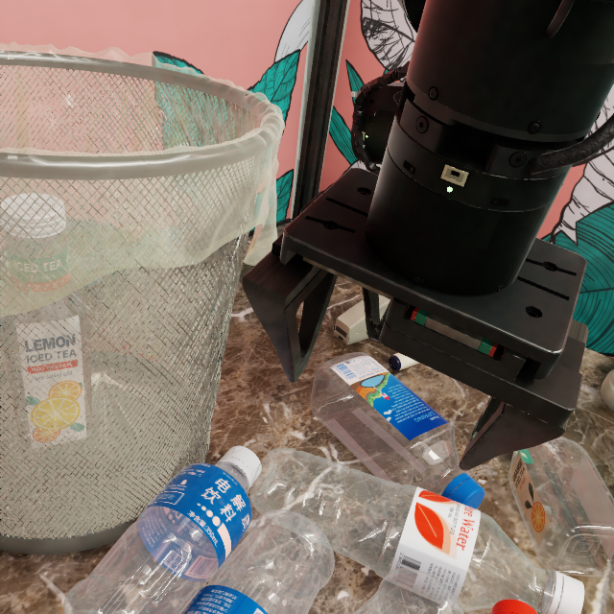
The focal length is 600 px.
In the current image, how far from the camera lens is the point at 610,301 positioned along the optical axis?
79.6 cm

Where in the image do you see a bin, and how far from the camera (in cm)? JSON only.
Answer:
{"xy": [215, 357], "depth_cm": 41.2}

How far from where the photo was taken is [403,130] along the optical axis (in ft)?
0.597

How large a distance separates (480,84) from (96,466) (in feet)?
1.058

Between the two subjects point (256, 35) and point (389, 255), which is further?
point (256, 35)

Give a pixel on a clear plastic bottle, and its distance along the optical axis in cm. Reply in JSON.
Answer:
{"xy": [412, 454], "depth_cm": 47.3}

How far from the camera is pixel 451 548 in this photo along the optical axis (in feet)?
1.279

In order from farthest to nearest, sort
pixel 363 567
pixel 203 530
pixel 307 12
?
1. pixel 307 12
2. pixel 363 567
3. pixel 203 530

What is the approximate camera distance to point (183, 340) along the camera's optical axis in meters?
0.362

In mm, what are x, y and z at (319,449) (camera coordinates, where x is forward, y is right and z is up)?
(539, 12, -127)

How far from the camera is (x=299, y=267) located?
243mm

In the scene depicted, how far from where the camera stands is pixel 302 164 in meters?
1.000

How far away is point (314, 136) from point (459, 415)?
544 mm

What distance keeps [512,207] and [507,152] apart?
0.062 ft

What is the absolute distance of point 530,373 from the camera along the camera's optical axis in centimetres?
20.3

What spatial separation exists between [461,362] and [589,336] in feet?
2.331

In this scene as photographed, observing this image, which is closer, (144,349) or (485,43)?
(485,43)

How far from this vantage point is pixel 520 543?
477 mm

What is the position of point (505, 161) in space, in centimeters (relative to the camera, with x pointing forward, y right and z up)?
(16.7, 5.5, 4.0)
